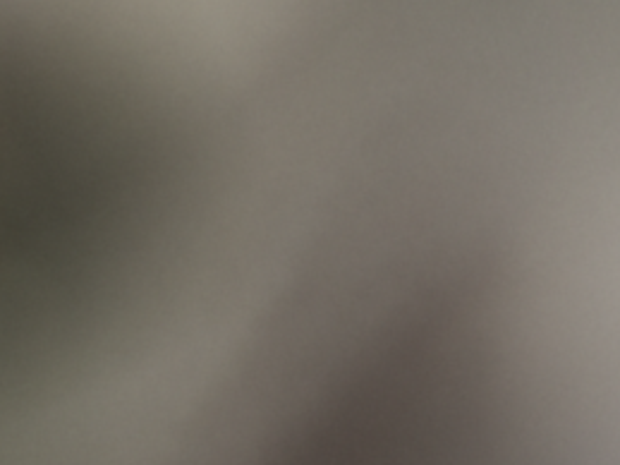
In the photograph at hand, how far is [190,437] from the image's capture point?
0.236 metres

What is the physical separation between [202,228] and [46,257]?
2.2 centimetres

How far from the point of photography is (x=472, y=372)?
203 millimetres

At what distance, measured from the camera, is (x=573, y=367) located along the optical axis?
187mm

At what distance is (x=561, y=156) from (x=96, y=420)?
0.224 ft

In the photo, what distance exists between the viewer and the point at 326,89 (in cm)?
24.2

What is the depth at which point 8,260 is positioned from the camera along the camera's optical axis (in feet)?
0.859

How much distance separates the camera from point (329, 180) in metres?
0.238

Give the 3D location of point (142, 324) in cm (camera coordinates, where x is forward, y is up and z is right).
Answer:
(25.0, -1.1, -2.0)

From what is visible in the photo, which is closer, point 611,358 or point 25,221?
point 611,358

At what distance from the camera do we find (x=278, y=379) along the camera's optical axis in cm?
23.1

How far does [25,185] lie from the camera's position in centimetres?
26.4

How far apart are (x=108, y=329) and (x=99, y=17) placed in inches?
1.56

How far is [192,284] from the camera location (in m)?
0.248

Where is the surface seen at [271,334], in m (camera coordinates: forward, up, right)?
(0.236, -0.011, -0.004)

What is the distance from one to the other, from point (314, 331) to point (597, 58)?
0.148 feet

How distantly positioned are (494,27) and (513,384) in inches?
1.78

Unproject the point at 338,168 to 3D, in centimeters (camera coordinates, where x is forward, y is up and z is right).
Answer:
(23.8, 0.7, 0.3)
